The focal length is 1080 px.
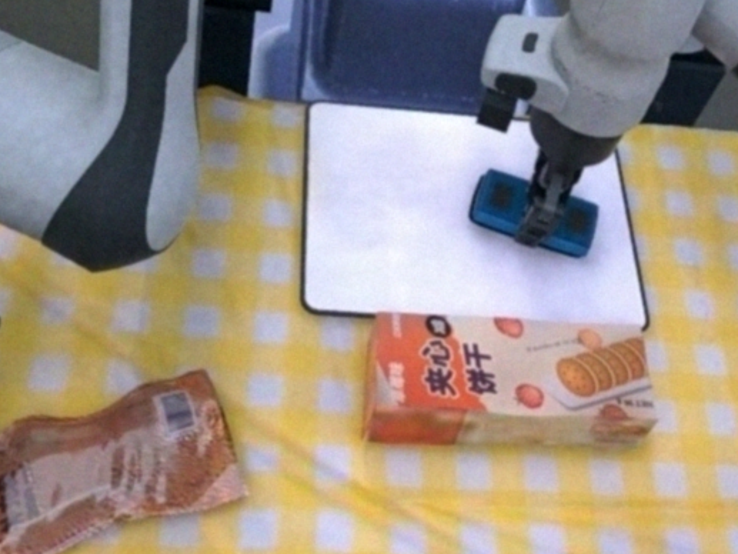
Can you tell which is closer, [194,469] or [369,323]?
[194,469]

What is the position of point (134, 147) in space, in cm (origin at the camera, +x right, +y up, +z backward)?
(-11.5, 6.4, -54.0)

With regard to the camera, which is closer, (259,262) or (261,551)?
(261,551)

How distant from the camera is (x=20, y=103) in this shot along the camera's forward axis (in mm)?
552

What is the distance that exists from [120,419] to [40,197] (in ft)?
0.963

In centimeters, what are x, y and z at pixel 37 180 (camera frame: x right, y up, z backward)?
(-16.4, 4.9, -55.1)

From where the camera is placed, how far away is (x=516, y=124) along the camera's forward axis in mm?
1025

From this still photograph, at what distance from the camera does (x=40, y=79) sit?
0.561 metres

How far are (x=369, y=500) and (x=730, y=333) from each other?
1.192 feet

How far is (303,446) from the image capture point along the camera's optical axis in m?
0.829

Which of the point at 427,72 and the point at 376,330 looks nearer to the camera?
the point at 376,330

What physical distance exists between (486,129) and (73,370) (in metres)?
0.432

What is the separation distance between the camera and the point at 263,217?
36.66 inches

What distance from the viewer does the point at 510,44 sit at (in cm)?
79.4

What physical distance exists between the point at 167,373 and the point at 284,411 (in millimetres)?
94

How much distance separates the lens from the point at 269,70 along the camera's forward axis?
1.477 metres

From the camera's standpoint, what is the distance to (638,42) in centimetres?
70.5
